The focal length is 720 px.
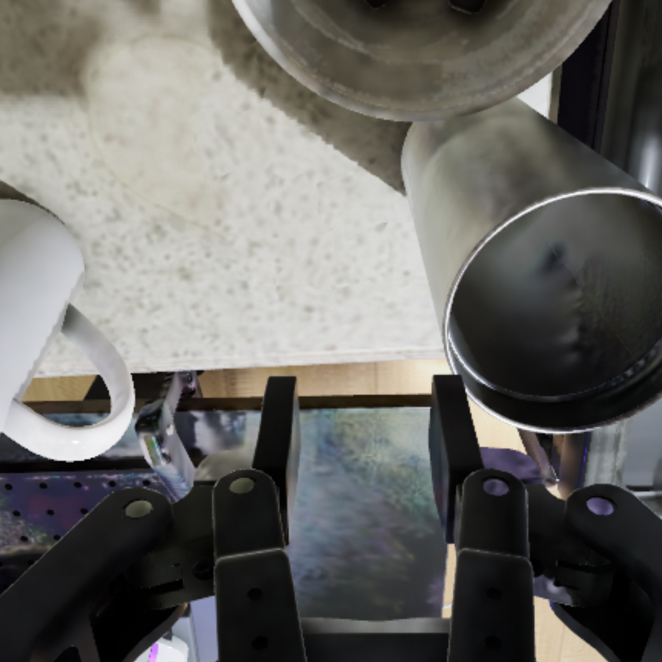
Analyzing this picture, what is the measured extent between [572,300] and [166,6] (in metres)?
0.230

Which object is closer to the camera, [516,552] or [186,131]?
[516,552]

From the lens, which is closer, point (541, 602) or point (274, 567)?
point (274, 567)

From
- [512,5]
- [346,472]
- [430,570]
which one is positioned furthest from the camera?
[430,570]

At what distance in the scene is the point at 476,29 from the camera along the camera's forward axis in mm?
324

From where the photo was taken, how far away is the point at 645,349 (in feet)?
0.764

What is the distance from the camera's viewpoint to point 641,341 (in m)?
0.237

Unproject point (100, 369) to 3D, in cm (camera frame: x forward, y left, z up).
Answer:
(35.4, 11.2, -1.9)

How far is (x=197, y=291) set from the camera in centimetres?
41.1

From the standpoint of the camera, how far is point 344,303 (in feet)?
1.357

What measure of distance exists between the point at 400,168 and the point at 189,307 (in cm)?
14.2

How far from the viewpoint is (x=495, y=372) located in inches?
9.64

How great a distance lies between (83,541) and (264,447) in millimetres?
40

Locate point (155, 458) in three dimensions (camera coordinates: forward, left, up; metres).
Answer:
(0.461, 0.111, -0.081)

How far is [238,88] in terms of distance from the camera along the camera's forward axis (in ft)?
1.180

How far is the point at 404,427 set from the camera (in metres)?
0.533

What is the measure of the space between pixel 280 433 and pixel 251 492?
2.1cm
